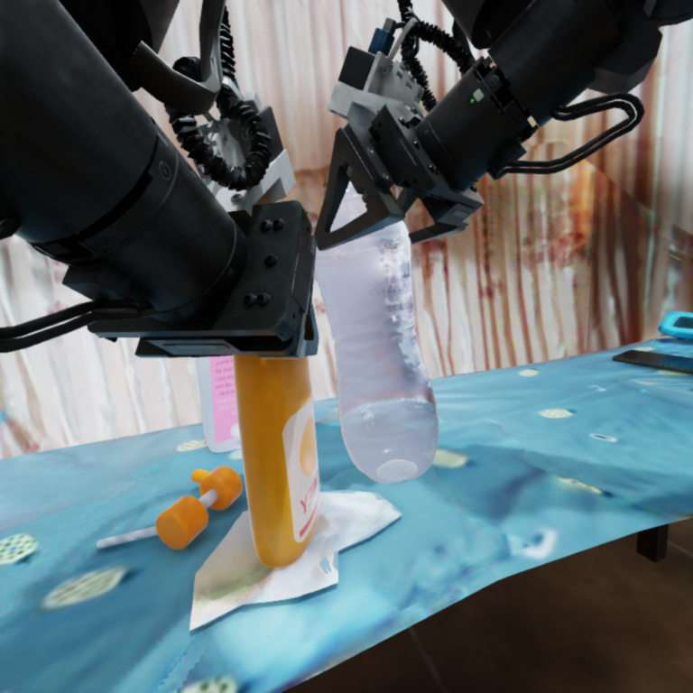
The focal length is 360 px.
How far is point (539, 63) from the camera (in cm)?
19.4
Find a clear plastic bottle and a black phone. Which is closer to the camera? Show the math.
Clear plastic bottle: at (379, 328), depth ≈ 28.8 cm
Black phone: at (675, 363), depth ≈ 59.9 cm
Compare the depths: 28.8 < 59.9
Closer to the camera: clear plastic bottle
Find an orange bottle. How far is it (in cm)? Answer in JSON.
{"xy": [288, 516], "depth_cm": 22.5}
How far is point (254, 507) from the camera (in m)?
0.223
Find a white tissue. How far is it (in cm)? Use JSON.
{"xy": [344, 521], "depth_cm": 27.3}
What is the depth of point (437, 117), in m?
0.231
